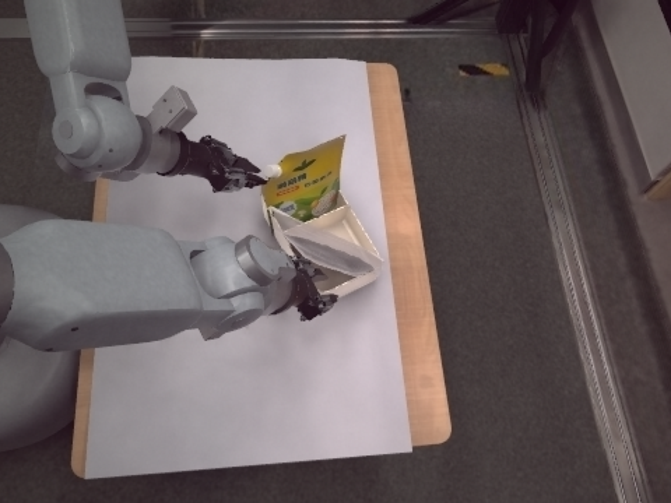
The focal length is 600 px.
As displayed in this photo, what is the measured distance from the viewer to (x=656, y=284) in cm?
180.4

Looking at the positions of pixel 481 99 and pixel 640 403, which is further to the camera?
pixel 481 99

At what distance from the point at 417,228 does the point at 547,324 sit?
2.552 ft

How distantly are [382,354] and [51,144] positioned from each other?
131.9 centimetres

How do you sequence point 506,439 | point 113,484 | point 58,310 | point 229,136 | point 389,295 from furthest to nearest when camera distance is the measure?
point 506,439 → point 113,484 → point 229,136 → point 389,295 → point 58,310

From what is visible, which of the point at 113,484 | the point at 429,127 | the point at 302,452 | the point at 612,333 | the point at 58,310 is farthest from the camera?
the point at 429,127

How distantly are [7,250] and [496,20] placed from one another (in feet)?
6.77

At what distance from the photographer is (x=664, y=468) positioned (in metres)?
1.58

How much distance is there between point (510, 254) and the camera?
180.6 cm

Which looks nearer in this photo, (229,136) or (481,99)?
(229,136)

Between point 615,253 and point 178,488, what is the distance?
142.0cm

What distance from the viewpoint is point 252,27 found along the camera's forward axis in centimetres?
206.0

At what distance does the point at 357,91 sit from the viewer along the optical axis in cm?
124.7

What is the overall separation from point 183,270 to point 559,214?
1.53m

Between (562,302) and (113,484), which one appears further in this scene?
(562,302)

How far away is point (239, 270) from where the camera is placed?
2.088 feet

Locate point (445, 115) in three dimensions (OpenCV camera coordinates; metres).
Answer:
(0.368, -0.456, 2.001)

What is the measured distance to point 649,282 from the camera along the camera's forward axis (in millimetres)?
1804

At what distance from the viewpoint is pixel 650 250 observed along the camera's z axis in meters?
1.85

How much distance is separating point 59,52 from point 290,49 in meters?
1.42

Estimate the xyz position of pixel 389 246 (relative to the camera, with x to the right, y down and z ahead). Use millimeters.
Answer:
(102, -9, 1129)

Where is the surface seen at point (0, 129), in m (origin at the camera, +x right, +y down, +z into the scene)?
(-0.983, -0.361, 1.845)

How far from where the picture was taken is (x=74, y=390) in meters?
1.37
